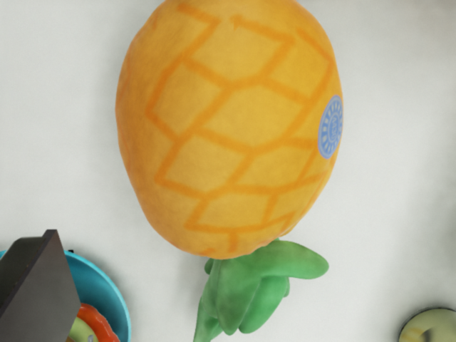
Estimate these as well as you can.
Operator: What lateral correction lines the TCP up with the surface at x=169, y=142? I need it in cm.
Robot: Left: 2.8 centimeters.
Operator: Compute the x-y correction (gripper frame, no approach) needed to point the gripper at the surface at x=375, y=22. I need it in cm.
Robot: Right: 6.0 centimeters / up: 2.9 centimeters.
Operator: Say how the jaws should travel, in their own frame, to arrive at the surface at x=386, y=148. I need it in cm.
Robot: Right: 7.3 centimeters / down: 3.1 centimeters / forward: 10.3 centimeters.
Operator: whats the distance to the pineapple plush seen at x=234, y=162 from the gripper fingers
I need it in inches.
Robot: 1.0 inches.
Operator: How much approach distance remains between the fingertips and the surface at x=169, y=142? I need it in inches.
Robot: 1.1 inches.
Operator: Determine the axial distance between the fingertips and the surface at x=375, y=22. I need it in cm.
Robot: 12.0 centimeters.
